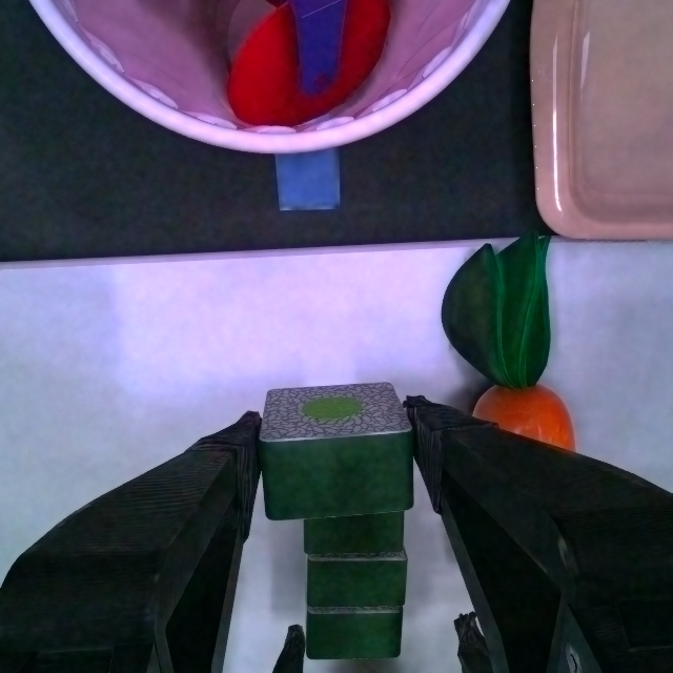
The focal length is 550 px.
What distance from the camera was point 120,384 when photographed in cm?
22.1

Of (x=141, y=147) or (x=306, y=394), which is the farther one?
(x=141, y=147)

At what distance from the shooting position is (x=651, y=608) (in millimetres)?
69

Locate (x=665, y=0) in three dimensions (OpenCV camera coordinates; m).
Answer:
(0.122, -0.125, 0.204)

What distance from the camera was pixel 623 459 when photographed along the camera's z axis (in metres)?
0.241

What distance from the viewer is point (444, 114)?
0.693 feet

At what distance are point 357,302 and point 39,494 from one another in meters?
0.156

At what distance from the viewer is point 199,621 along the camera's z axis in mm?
102

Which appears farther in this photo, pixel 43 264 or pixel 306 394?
pixel 43 264

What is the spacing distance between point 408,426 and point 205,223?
0.127m

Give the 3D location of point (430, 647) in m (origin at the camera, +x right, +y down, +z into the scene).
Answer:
(0.044, 0.146, 0.257)

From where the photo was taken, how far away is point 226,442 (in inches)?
4.76

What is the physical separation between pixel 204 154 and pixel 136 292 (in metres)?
0.060

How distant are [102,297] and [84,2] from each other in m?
0.123

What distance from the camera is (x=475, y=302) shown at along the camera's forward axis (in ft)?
0.680

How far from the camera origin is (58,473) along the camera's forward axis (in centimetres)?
22.8

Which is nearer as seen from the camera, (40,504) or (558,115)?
(558,115)
